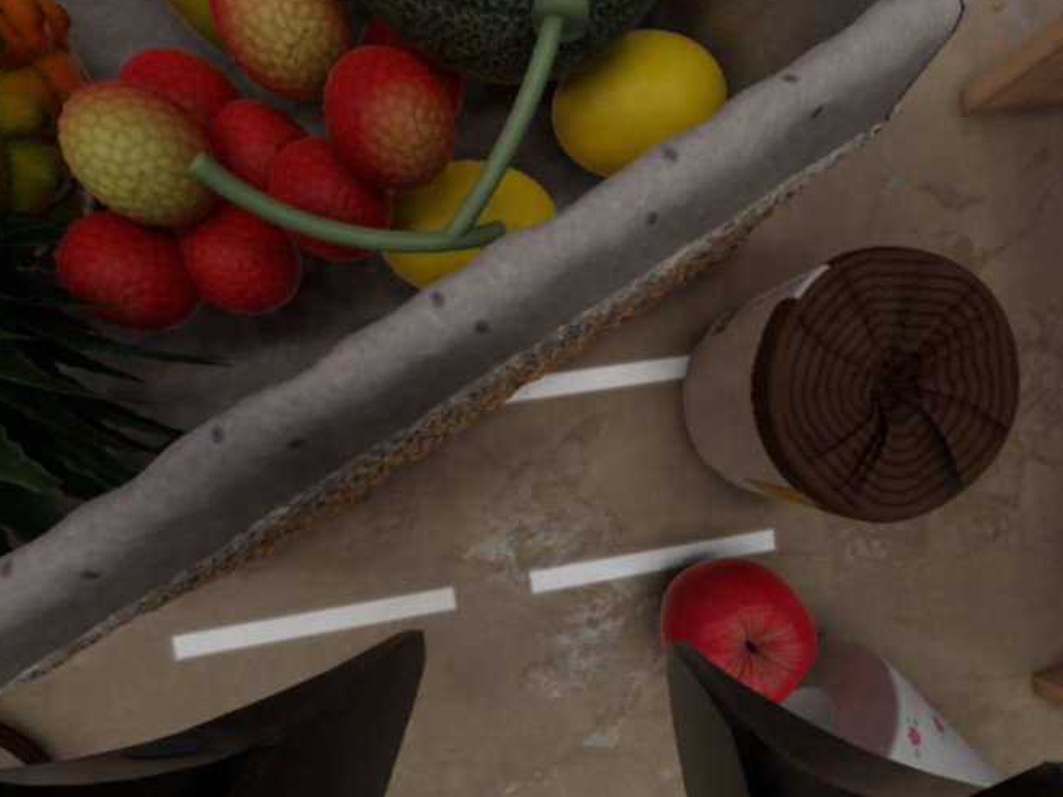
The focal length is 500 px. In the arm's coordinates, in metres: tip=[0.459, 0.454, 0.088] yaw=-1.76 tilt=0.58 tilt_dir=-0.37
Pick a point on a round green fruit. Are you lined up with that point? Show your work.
Round green fruit: pixel (488, 2)
Spot straight below the gripper: (536, 516)
Offset right in the image: about -0.018 m
Offset up in the image: about 0.164 m
Image right, in the arm's axes = (cos(yaw), sin(yaw)) = (cos(-1.76), sin(-1.76)) = (-0.188, -0.982)
Image up, in the arm's axes = (-sin(yaw), cos(yaw)) = (0.982, -0.188)
Move = offset right * image right + offset up * image up = -0.018 * (-0.188, -0.982) + 0.164 * (0.982, -0.188) = (0.164, -0.013) m
New position = tip + move = (0.459, 0.454) + (0.164, -0.013) = (0.623, 0.441) m
Distance to move = sqrt(0.164^2 + (-0.013)^2) = 0.165 m
Lined up (within 0.02 m)? 0.165 >= 0.02, so no
